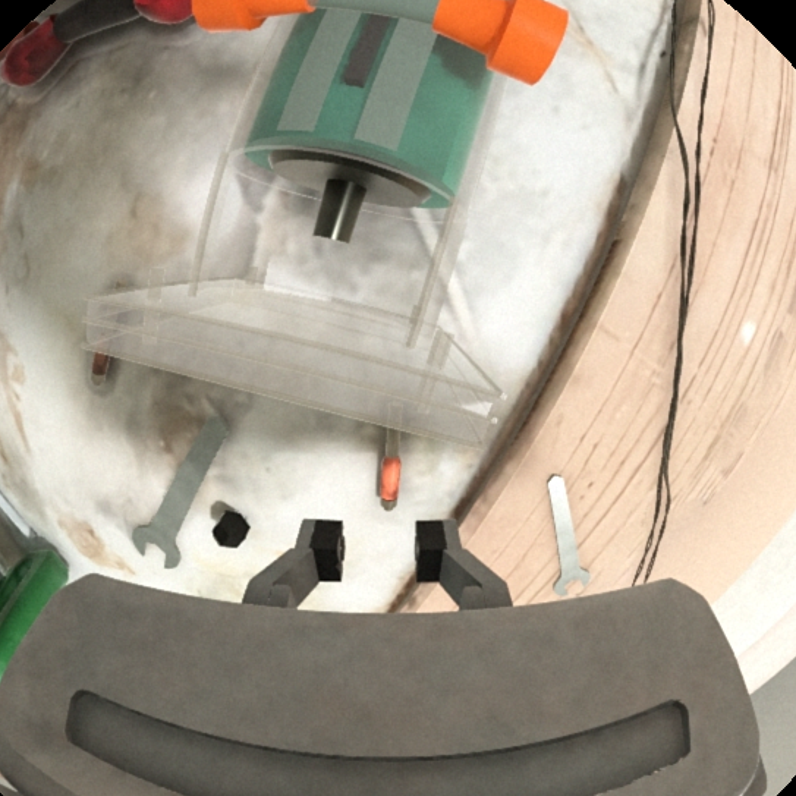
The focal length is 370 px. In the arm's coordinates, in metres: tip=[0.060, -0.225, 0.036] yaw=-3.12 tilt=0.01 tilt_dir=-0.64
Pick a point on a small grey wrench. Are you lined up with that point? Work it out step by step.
Small grey wrench: at (566, 529)
Where the gripper would land: (382, 469)
Offset right in the picture ≈ 0.097 m
Offset up in the picture ≈ -0.031 m
Picture right, in the arm's axes = (cos(yaw), sin(yaw)) = (cos(-3.12), sin(-3.12)) = (-1.000, -0.022)
Picture up, in the arm's axes = (-sin(yaw), cos(yaw)) = (0.022, -1.000)
Move = offset right × picture right + offset up × picture up = 0.097 × (-1.000, -0.022) + (-0.031) × (0.022, -1.000) = (-0.098, 0.029) m
Target = tip + move = (0.060, -0.225) + (-0.098, 0.029) = (-0.038, -0.196) m
Length of the move = √((-0.098)² + 0.029²) = 0.102 m
Lined up (within 0.02 m)? 0.102 ≥ 0.02, so no
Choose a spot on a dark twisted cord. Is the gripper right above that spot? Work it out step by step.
Dark twisted cord: at (657, 506)
Where the gripper would land: (382, 469)
Offset right in the picture ≈ 0.156 m
Offset up in the picture ≈ -0.020 m
Picture right, in the arm's axes = (cos(yaw), sin(yaw)) = (cos(-3.12), sin(-3.12)) = (-1.000, -0.022)
Picture up, in the arm's axes = (-sin(yaw), cos(yaw)) = (0.022, -1.000)
Move = offset right × picture right + offset up × picture up = 0.156 × (-1.000, -0.022) + (-0.020) × (0.022, -1.000) = (-0.156, 0.017) m
Target = tip + move = (0.060, -0.225) + (-0.156, 0.017) = (-0.096, -0.208) m
Length of the move = √((-0.156)² + 0.017²) = 0.157 m
Lined up (within 0.02 m)? 0.157 ≥ 0.02, so no
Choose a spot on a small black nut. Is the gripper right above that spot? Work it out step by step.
Small black nut: at (226, 537)
Where the gripper would land: (382, 469)
Offset right in the picture ≈ -0.084 m
Offset up in the picture ≈ -0.038 m
Picture right, in the arm's axes = (cos(yaw), sin(yaw)) = (cos(-3.12), sin(-3.12)) = (-1.000, -0.022)
Picture up, in the arm's axes = (-sin(yaw), cos(yaw)) = (0.022, -1.000)
Move = offset right × picture right + offset up × picture up = -0.084 × (-1.000, -0.022) + (-0.038) × (0.022, -1.000) = (0.083, 0.040) m
Target = tip + move = (0.060, -0.225) + (0.083, 0.040) = (0.143, -0.185) m
Length of the move = √(0.083² + 0.040²) = 0.092 m
Lined up (within 0.02 m)? 0.092 ≥ 0.02, so no
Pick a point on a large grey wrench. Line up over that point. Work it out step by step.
Large grey wrench: at (182, 484)
Where the gripper would land: (382, 469)
Offset right in the picture ≈ -0.113 m
Offset up in the picture ≈ -0.017 m
Picture right, in the arm's axes = (cos(yaw), sin(yaw)) = (cos(-3.12), sin(-3.12)) = (-1.000, -0.022)
Picture up, in the arm's axes = (-sin(yaw), cos(yaw)) = (0.022, -1.000)
Move = offset right × picture right + offset up × picture up = -0.113 × (-1.000, -0.022) + (-0.017) × (0.022, -1.000) = (0.113, 0.019) m
Target = tip + move = (0.060, -0.225) + (0.113, 0.019) = (0.173, -0.206) m
Length of the move = √(0.113² + 0.019²) = 0.115 m
Lined up before the move (within 0.02 m)? 0.115 ≥ 0.02, so no
